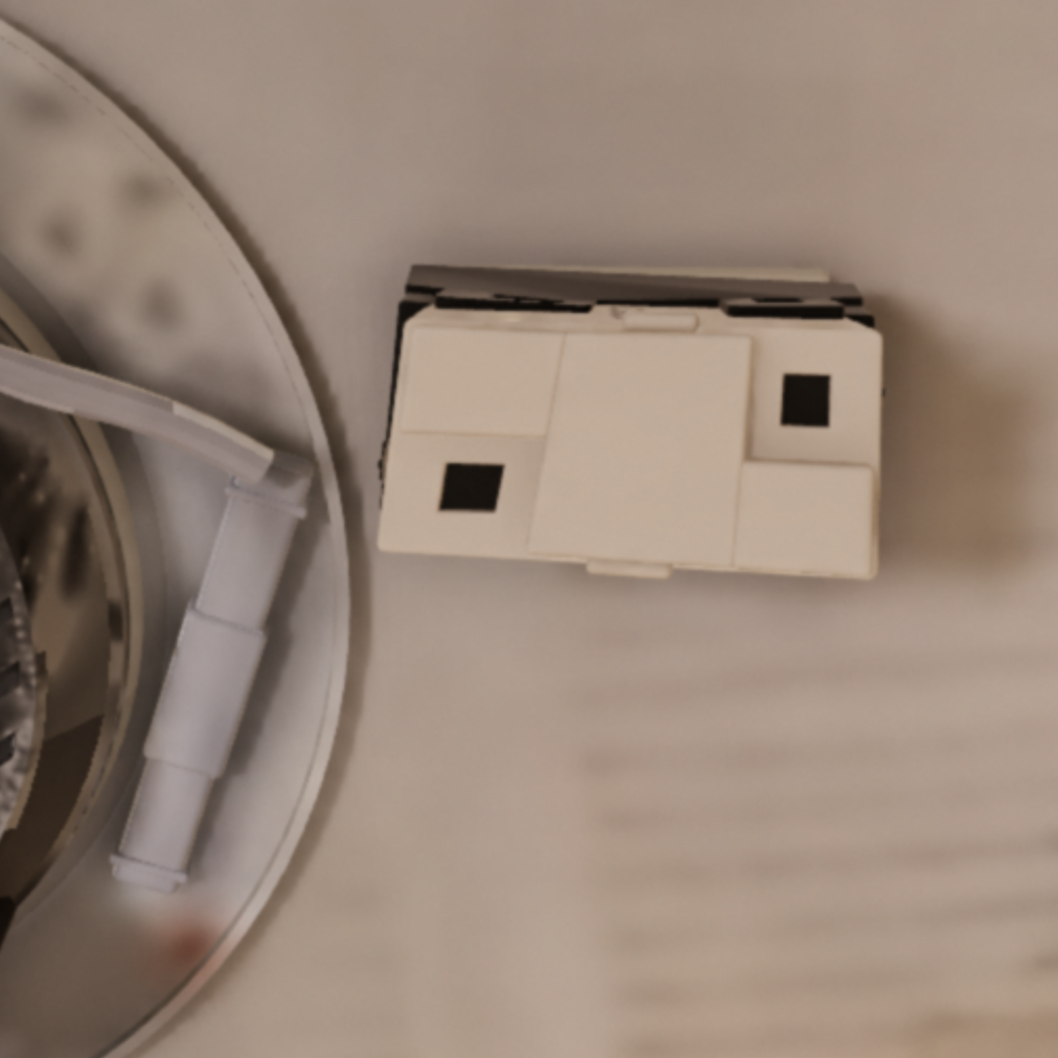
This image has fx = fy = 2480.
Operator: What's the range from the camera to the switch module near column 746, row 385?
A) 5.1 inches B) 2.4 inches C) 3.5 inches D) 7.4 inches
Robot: D
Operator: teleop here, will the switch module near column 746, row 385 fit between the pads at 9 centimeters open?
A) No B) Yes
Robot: B
